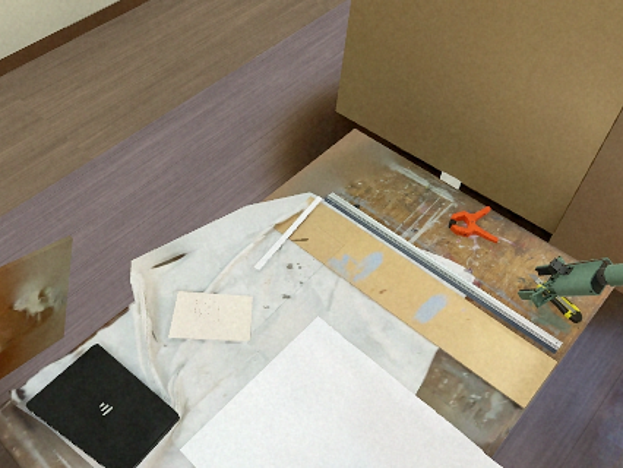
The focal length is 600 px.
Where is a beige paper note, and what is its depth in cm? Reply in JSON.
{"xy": [228, 322], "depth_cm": 170.9}
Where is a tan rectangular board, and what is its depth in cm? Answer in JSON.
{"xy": [402, 288], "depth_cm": 177.7}
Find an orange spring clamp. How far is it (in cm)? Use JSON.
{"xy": [465, 231], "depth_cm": 188.1}
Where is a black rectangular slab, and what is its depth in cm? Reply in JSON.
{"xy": [130, 424], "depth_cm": 149.7}
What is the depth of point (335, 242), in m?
1.89
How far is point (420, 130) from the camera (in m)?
3.03
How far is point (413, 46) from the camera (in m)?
2.80
